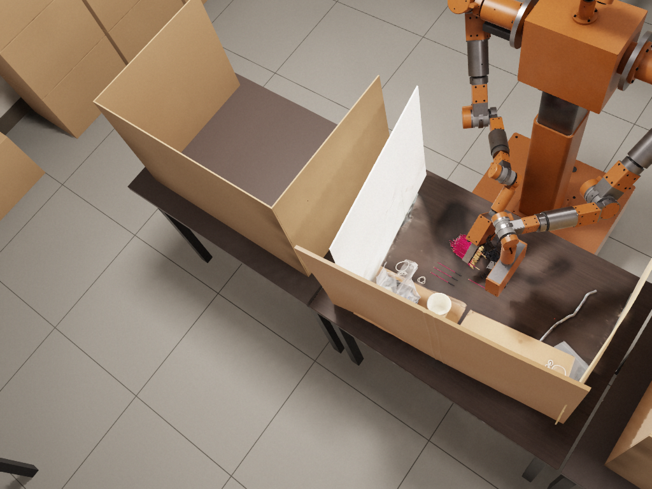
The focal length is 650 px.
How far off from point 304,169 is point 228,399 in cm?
142.8

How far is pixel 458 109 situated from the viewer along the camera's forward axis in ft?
10.97

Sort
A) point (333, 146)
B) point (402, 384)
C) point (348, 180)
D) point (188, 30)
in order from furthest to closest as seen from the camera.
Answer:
point (402, 384), point (188, 30), point (348, 180), point (333, 146)

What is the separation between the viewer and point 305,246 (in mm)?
2130

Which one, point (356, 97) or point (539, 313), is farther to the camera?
point (356, 97)

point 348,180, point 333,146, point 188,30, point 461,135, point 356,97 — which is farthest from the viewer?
point 356,97

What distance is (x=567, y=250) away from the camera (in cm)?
213.7

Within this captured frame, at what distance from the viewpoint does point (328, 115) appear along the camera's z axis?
3.48 meters

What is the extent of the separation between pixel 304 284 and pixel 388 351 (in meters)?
0.38

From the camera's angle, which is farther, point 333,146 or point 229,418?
point 229,418

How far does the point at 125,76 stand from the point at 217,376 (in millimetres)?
1413

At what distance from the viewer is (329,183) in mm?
2042

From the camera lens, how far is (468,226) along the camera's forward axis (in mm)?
2240

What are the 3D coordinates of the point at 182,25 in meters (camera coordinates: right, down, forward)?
(-0.505, -0.771, 2.282)

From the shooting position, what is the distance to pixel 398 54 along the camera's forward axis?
3.57 meters

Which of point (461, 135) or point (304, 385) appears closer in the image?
point (304, 385)

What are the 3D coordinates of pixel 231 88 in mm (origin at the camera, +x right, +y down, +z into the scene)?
(-389, -643, 2669)

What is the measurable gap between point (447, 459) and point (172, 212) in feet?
4.82

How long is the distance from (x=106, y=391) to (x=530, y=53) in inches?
91.96

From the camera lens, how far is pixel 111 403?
3.00 meters

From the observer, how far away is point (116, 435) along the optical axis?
2.93 metres

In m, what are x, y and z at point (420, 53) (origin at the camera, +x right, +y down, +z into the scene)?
(0.516, -1.041, 3.544)

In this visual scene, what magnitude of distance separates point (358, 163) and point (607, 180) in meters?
0.76
